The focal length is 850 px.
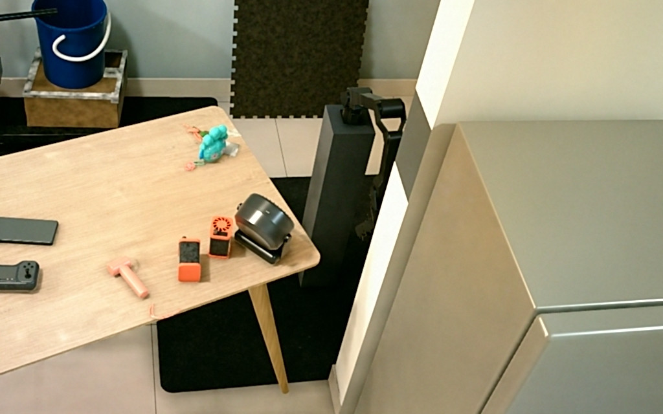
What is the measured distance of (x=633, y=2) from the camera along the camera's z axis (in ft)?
5.765

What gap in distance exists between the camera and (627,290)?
5.335ft

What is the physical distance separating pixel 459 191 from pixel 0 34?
2399mm

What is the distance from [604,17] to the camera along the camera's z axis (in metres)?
1.773

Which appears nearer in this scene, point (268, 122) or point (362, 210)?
point (362, 210)

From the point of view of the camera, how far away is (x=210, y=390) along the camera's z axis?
2913 mm

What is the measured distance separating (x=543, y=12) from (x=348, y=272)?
178.4 centimetres

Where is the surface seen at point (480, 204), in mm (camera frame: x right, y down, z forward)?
(312, -6, 1785)

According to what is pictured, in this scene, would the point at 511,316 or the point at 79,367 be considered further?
the point at 79,367

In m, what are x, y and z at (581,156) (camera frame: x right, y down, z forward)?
(0.552, -0.111, 1.874)

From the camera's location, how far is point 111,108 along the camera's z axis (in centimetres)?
342.1

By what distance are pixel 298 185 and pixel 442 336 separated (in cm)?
170.9

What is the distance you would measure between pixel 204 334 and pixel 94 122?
1.034 metres

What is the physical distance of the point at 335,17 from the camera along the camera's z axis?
3.691 m

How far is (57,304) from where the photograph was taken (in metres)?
2.159

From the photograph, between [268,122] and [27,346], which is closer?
[27,346]

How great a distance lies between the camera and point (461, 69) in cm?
180.9
